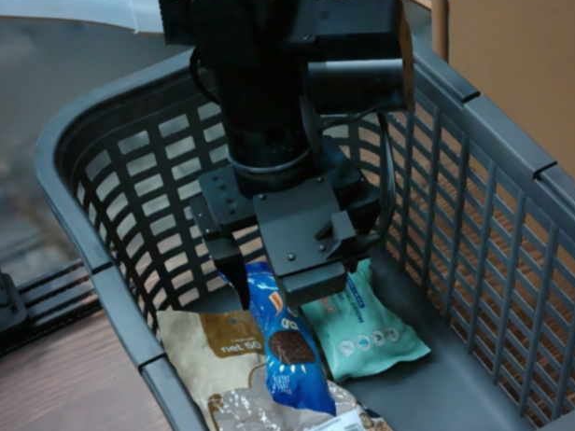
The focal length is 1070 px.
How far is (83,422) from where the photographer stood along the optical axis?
951 millimetres

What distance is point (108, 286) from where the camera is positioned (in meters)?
0.686

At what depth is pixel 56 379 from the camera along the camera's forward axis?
0.987 metres

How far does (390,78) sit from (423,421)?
1.137ft

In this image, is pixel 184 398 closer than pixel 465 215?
Yes

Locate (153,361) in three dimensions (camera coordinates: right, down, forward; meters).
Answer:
(-0.081, 0.088, 0.644)

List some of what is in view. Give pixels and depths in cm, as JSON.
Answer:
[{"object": "gray plastic basket", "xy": [410, 407], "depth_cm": 88.8}]

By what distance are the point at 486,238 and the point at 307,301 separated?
18.2cm

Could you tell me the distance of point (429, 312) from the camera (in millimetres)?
943

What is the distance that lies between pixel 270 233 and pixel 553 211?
188 millimetres

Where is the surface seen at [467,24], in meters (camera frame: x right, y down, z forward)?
(0.167, -0.177, 0.995)

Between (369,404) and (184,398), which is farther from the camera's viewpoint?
(369,404)

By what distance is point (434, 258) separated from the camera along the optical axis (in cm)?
102.9

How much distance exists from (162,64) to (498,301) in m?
0.318

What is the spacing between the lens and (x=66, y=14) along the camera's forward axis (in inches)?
25.40

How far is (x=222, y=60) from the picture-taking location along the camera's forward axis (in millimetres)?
636

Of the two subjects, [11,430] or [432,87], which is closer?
[432,87]

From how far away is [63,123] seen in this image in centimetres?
80.1
